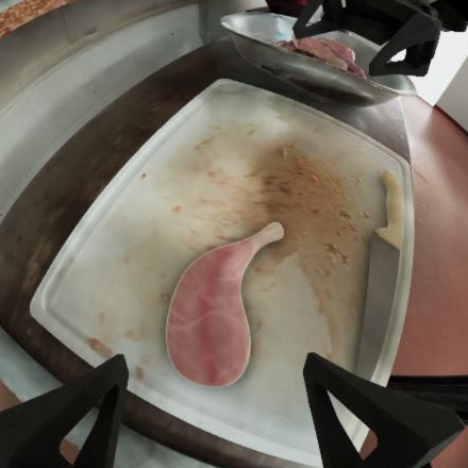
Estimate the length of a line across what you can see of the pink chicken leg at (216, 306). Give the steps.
Real span ~ 13.2 cm
Edges: (195, 383), (234, 242)
Span in pixels = sqrt((234 - 195)**2 + (383 - 242)**2) = 146 px
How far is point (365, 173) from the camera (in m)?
0.302
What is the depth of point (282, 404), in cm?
19.8
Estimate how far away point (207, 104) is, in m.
0.331
